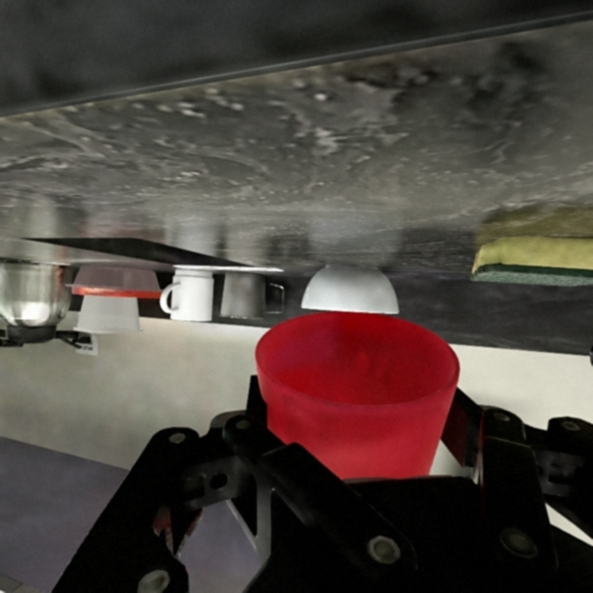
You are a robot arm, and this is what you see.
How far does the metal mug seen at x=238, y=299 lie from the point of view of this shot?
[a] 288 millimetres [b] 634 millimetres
[b] 634 millimetres
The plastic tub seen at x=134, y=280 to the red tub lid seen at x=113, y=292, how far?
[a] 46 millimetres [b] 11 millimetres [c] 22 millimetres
[a] 46 millimetres
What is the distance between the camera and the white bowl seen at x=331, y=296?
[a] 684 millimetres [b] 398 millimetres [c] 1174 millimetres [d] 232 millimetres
[b] 398 millimetres
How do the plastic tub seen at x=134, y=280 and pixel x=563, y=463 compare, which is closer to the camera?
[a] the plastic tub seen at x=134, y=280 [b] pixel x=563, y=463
[b] pixel x=563, y=463
